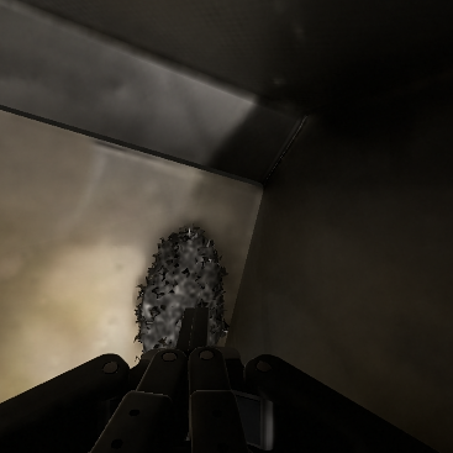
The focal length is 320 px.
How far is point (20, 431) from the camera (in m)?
0.077
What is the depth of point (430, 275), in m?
0.106
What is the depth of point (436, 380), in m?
0.097
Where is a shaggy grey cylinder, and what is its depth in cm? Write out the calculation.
Location: (163, 299)
Endpoints: (138, 291), (223, 289)
Apparent size = √((223 - 138)² + (291 - 289)²) = 85 px
True size ≈ 5.3 cm
Distance = focal length · true size / apparent size = 320 · 5.3 / 85 = 20.0 cm
